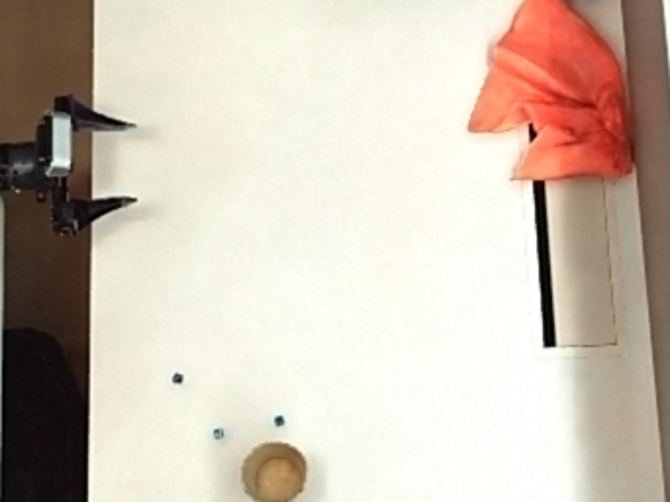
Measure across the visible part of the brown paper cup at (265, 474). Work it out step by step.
Real size ≈ 8.3 cm
Opposite edges: (240, 474), (307, 474)
Apparent size = 307 - 240 = 67 px
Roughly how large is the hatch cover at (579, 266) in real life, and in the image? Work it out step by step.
Real size ≈ 21.7 cm
Opposite edges: (574, 176), (585, 344)
Apparent size = √((585 - 574)² + (344 - 176)²) = 168 px
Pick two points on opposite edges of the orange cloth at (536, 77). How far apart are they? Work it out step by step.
Real size ≈ 17.9 cm
Opposite edges: (483, 79), (620, 75)
Apparent size = √((620 - 483)² + (79 - 75)²) = 137 px
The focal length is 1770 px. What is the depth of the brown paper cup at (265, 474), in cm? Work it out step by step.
Distance = focal length × real size / apparent size = 1770 × 8.3 / 67 = 219.3 cm
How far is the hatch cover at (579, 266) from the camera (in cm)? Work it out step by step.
Distance = focal length × real size / apparent size = 1770 × 21.7 / 168 = 228.6 cm
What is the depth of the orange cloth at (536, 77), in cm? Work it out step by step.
Distance = focal length × real size / apparent size = 1770 × 17.9 / 137 = 231.3 cm
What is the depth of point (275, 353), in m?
2.198
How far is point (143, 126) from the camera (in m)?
2.280
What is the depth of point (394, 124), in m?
2.302
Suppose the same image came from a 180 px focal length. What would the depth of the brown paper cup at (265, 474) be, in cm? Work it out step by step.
Distance = focal length × real size / apparent size = 180 × 8.3 / 67 = 22.3 cm
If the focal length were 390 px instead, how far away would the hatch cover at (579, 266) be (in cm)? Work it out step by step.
Distance = focal length × real size / apparent size = 390 × 21.7 / 168 = 50.4 cm
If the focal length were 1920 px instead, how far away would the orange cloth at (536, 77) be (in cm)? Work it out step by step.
Distance = focal length × real size / apparent size = 1920 × 17.9 / 137 = 250.9 cm
